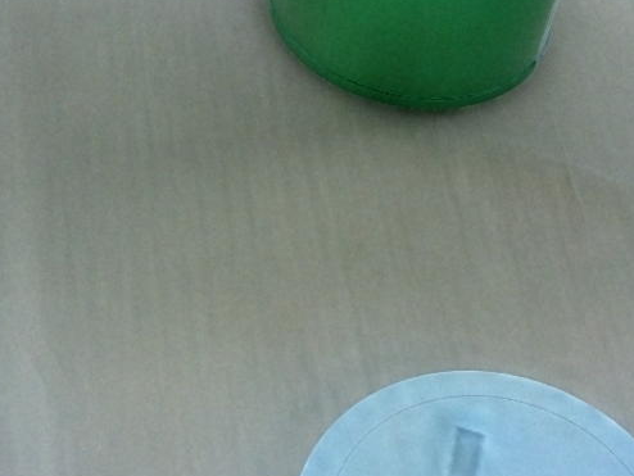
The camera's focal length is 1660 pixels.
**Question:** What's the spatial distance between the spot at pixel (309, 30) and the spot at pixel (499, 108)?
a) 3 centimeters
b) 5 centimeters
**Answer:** b) 5 centimeters

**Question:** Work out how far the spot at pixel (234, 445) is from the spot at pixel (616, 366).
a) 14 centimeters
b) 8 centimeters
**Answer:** b) 8 centimeters

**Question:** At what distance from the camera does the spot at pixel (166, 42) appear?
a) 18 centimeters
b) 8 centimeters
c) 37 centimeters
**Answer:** c) 37 centimeters

